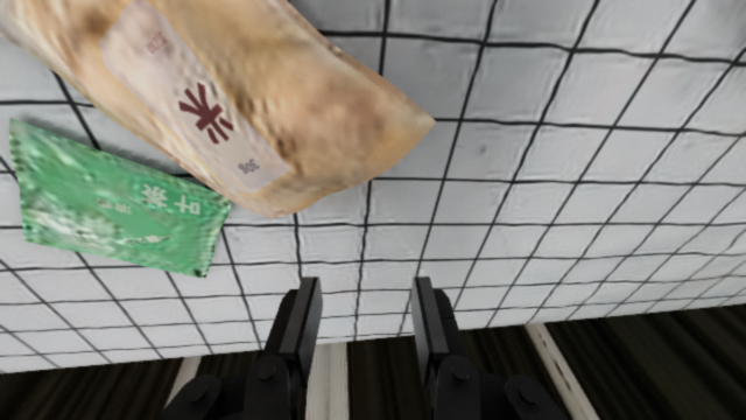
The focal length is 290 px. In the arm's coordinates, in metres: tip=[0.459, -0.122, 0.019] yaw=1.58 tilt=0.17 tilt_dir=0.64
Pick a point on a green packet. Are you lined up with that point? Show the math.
Green packet: pixel (99, 212)
Where the gripper would land: (356, 198)
Offset right in the picture ≈ -0.145 m
Offset up in the picture ≈ 0.008 m, after correcting for the viewing angle (in raw pixels, the point is below the landing spot)
Picture right, in the arm's axes = (cos(yaw), sin(yaw)) = (cos(1.58), sin(1.58)) = (-0.009, 1.000)
Picture up, in the arm's axes = (-sin(yaw), cos(yaw)) = (-1.000, -0.009)
Move = offset right × picture right + offset up × picture up = -0.145 × (-0.009, 1.000) + 0.008 × (-1.000, -0.009) = (-0.007, -0.145) m
New position = tip + move = (0.459, -0.122) + (-0.007, -0.145) = (0.452, -0.267) m
Distance to move = √((-0.007)² + (-0.145)²) = 0.145 m
Lined up (within 0.02 m)? 0.145 ≥ 0.02, so no
